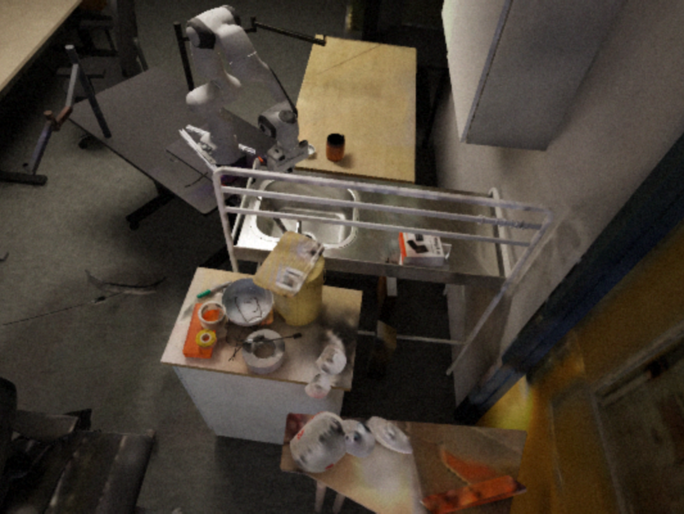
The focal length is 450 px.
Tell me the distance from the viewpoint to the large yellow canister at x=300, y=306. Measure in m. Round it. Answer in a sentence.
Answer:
Along the camera's viewing axis, the large yellow canister at x=300, y=306 is 1.5 metres out.
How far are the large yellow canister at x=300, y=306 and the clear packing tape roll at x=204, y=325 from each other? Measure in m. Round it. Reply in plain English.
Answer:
Straight-line distance, the large yellow canister at x=300, y=306 to the clear packing tape roll at x=204, y=325: 0.3 metres.
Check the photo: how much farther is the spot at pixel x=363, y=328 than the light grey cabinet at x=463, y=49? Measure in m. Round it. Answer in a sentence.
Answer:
The spot at pixel x=363, y=328 is more remote from the camera than the light grey cabinet at x=463, y=49 by 1.0 metres.
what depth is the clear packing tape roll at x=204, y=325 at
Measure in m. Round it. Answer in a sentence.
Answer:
The camera is separated from the clear packing tape roll at x=204, y=325 by 1.6 metres.
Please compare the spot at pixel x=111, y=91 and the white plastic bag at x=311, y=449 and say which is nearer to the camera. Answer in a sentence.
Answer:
Weighing the spot at pixel x=111, y=91 against the white plastic bag at x=311, y=449 for camera distance, the nearer is the white plastic bag at x=311, y=449.
